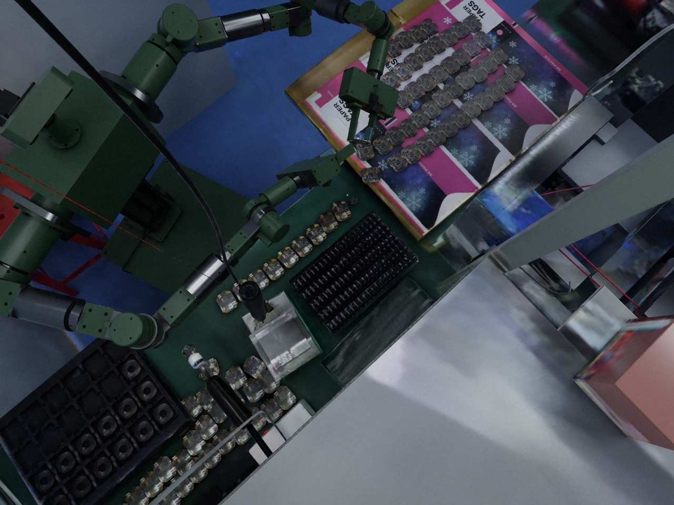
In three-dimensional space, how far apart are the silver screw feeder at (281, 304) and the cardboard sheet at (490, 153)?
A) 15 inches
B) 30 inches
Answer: B
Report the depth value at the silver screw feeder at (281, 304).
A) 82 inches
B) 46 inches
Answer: B
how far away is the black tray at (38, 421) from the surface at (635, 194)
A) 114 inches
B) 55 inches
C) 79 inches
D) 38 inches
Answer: B
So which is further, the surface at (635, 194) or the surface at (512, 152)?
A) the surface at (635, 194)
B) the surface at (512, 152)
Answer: B
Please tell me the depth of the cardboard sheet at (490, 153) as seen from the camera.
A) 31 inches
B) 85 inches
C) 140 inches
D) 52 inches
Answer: D
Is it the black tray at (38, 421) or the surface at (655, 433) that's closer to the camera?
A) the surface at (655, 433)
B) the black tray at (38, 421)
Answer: A
